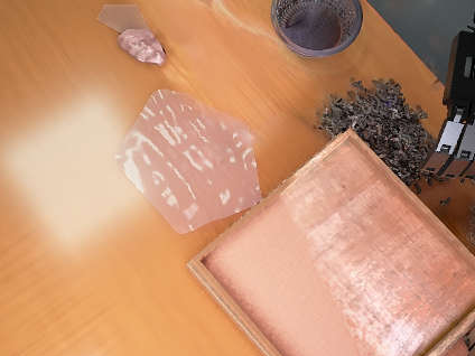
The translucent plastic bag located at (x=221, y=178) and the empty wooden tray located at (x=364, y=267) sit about 32 centimetres from each other.
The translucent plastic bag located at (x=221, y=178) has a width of 29 centimetres.
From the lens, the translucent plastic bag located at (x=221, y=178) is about 132 centimetres away.
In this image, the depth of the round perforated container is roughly 142 centimetres.
